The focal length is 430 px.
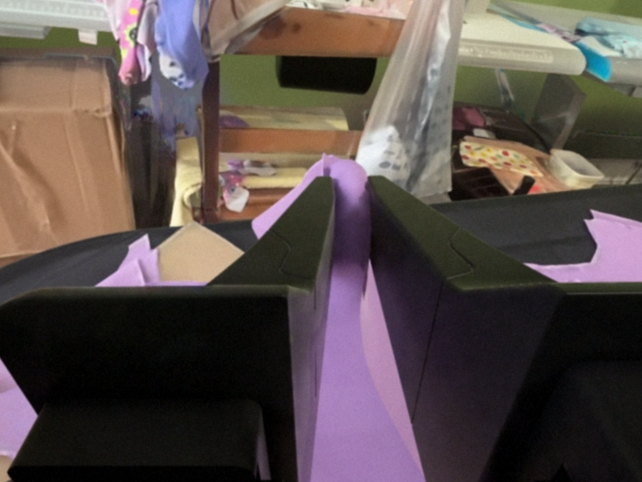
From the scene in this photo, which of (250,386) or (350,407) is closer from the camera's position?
(250,386)

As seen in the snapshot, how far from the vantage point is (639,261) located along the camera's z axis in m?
0.403

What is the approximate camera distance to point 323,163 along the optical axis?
0.119 meters

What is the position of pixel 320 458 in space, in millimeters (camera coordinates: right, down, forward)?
(0, 82, 164)

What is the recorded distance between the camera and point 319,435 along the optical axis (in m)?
0.157

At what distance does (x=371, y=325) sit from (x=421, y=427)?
0.058 meters

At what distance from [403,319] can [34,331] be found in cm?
6.1

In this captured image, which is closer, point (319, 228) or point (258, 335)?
point (258, 335)

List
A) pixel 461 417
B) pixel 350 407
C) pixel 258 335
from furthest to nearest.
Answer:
pixel 350 407, pixel 461 417, pixel 258 335

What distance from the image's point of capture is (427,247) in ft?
0.233

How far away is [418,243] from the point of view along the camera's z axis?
0.072m

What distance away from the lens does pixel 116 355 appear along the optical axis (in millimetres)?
41

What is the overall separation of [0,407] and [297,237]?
0.203m

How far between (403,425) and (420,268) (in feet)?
0.337

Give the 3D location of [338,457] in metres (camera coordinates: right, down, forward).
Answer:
(0.006, 0.081, 0.163)

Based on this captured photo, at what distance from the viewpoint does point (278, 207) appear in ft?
0.492

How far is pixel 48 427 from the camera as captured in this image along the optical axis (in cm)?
4.3

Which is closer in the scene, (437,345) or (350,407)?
(437,345)

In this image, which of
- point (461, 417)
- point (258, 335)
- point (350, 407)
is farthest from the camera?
point (350, 407)

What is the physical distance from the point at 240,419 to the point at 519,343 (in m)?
0.029

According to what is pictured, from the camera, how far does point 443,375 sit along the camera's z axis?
0.066 meters

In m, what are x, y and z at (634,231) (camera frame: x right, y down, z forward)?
(0.308, -0.009, 0.436)
